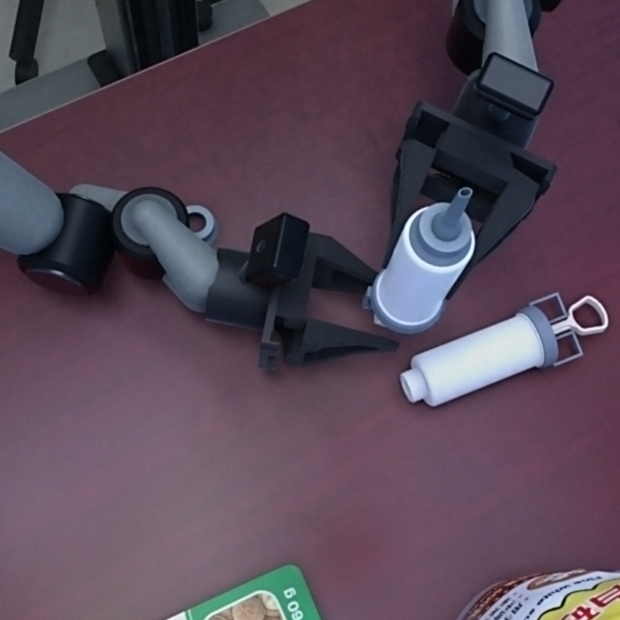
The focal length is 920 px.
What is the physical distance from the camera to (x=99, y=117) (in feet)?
2.67

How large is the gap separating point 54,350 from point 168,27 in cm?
56.4

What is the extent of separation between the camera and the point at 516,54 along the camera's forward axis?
23.95 inches

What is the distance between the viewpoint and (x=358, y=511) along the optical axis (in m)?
0.73

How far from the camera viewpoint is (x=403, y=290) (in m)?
0.58

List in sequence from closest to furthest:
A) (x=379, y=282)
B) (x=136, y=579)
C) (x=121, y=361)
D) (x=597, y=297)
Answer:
(x=379, y=282), (x=136, y=579), (x=121, y=361), (x=597, y=297)

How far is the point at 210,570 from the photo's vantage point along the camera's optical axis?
0.70 metres

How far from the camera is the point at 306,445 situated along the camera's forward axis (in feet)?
2.43

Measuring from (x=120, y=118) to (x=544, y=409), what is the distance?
443mm

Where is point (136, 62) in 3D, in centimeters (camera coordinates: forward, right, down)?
(121.8, -22.4, -32.0)

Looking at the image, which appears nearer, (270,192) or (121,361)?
(121,361)

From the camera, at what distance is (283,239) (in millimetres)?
597

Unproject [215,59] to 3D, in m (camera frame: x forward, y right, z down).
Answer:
(0.843, -0.085, -0.225)

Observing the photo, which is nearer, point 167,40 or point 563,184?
point 563,184

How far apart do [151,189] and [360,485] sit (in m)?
0.28

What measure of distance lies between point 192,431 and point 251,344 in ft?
0.28

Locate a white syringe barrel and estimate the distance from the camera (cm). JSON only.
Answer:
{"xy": [461, 375], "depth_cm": 72.4}

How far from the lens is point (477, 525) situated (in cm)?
73.1
